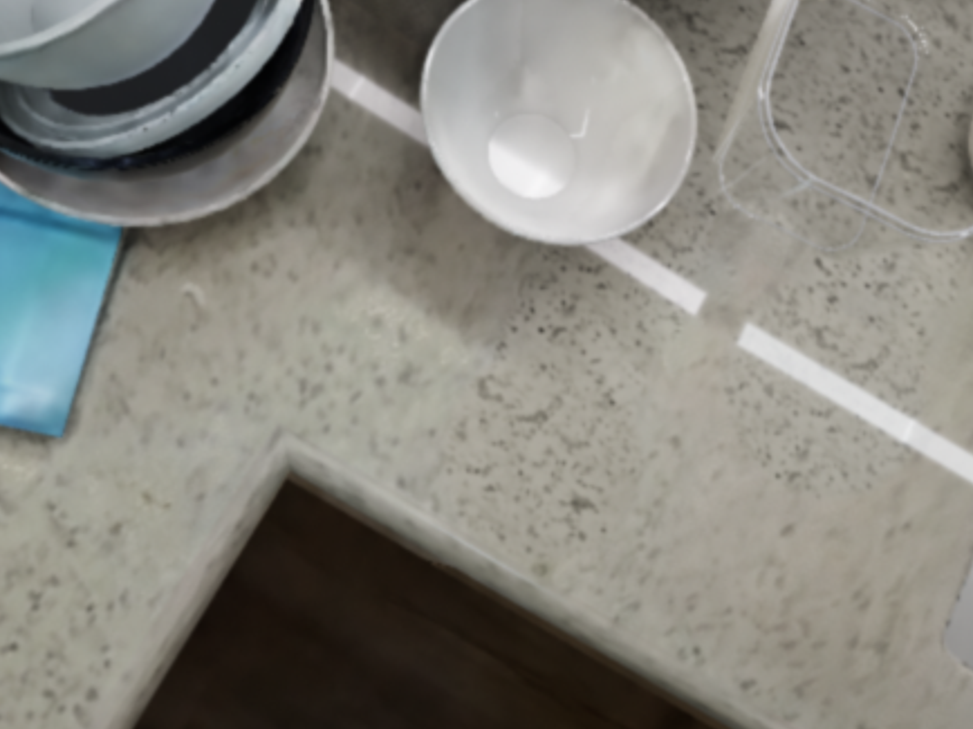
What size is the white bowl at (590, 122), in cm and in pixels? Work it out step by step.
Physical size ≈ 13.0 cm
Edge pixels: (457, 9), (659, 210)
Size in the image = sqrt((659 - 457)^2 + (210 - 9)^2) = 285 px
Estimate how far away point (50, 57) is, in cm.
29.8
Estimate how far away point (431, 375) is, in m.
0.429
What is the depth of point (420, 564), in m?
1.252
